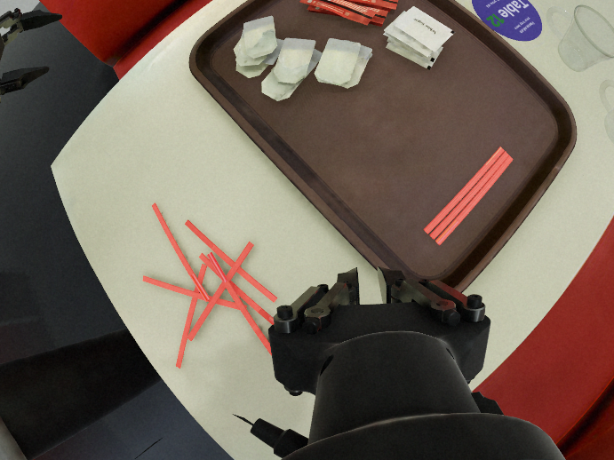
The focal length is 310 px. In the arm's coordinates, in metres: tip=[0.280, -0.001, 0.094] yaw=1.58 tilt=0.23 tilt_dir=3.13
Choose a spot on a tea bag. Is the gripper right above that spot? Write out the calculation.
Tea bag: at (337, 50)
Spot straight below the gripper: (363, 266)
Gap right in the picture ≈ -0.017 m
Gap up in the picture ≈ 0.229 m
Picture right, in the arm's axes = (cos(yaw), sin(yaw)) = (cos(1.58), sin(1.58)) = (-0.009, 1.000)
Picture up, in the arm's axes = (-sin(yaw), cos(yaw)) = (-1.000, -0.009)
Move = gap right × picture right + gap up × picture up = -0.017 × (-0.009, 1.000) + 0.229 × (-1.000, -0.009) = (-0.229, -0.019) m
Goal = tip + move = (0.280, -0.001) + (-0.229, -0.019) = (0.051, -0.020) m
Length of the move = √((-0.229)² + (-0.019)²) = 0.230 m
Lined up (within 0.02 m)? 0.230 ≥ 0.02, so no
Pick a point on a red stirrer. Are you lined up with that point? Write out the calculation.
Red stirrer: at (267, 346)
Spot straight below the gripper: (363, 266)
Gap right in the picture ≈ -0.099 m
Gap up in the picture ≈ -0.080 m
Picture right, in the arm's axes = (cos(yaw), sin(yaw)) = (cos(1.58), sin(1.58)) = (-0.009, 1.000)
Picture up, in the arm's axes = (-sin(yaw), cos(yaw)) = (-1.000, -0.009)
Move = gap right × picture right + gap up × picture up = -0.099 × (-0.009, 1.000) + (-0.080) × (-1.000, -0.009) = (0.081, -0.098) m
Goal = tip + move = (0.280, -0.001) + (0.081, -0.098) = (0.361, -0.099) m
Length of the move = √(0.081² + (-0.098)²) = 0.127 m
Lined up (within 0.02 m)? 0.127 ≥ 0.02, so no
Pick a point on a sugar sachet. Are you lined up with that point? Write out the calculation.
Sugar sachet: at (422, 50)
Spot straight below the gripper: (363, 266)
Gap right in the picture ≈ 0.074 m
Gap up in the picture ≈ 0.220 m
Picture right, in the arm's axes = (cos(yaw), sin(yaw)) = (cos(1.58), sin(1.58)) = (-0.009, 1.000)
Picture up, in the arm's axes = (-sin(yaw), cos(yaw)) = (-1.000, -0.009)
Move = gap right × picture right + gap up × picture up = 0.074 × (-0.009, 1.000) + 0.220 × (-1.000, -0.009) = (-0.221, 0.072) m
Goal = tip + move = (0.280, -0.001) + (-0.221, 0.072) = (0.059, 0.071) m
Length of the move = √((-0.221)² + 0.072²) = 0.232 m
Lined up (within 0.02 m)? 0.232 ≥ 0.02, so no
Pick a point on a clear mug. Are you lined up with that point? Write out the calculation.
Clear mug: at (586, 47)
Spot straight below the gripper: (363, 266)
Gap right in the picture ≈ 0.296 m
Gap up in the picture ≈ 0.240 m
Picture right, in the arm's axes = (cos(yaw), sin(yaw)) = (cos(1.58), sin(1.58)) = (-0.009, 1.000)
Picture up, in the arm's axes = (-sin(yaw), cos(yaw)) = (-1.000, -0.009)
Move = gap right × picture right + gap up × picture up = 0.296 × (-0.009, 1.000) + 0.240 × (-1.000, -0.009) = (-0.243, 0.294) m
Goal = tip + move = (0.280, -0.001) + (-0.243, 0.294) = (0.037, 0.293) m
Length of the move = √((-0.243)² + 0.294²) = 0.381 m
Lined up (within 0.02 m)? 0.381 ≥ 0.02, so no
